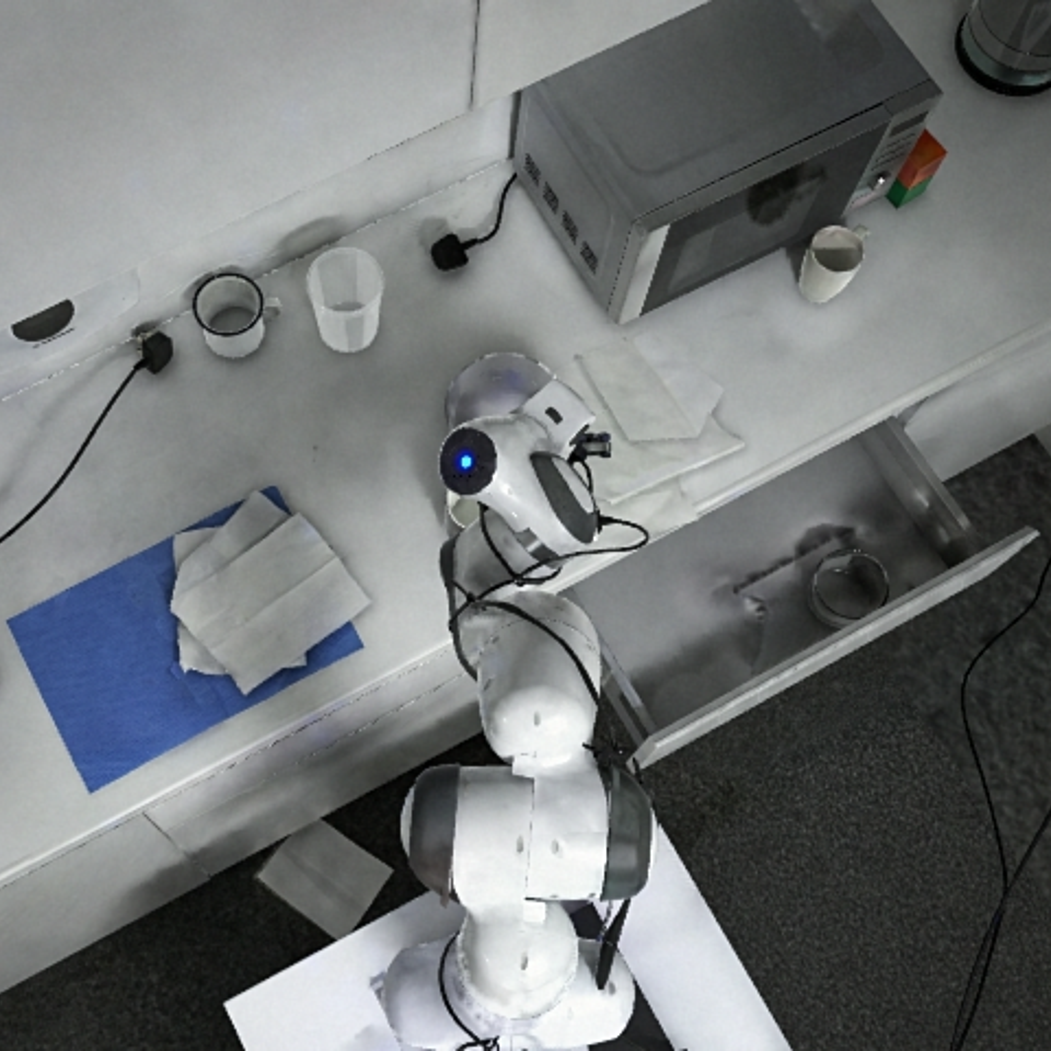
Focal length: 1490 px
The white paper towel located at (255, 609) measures 0.20 m across.
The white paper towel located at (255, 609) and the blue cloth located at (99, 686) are 0.22 m apart.
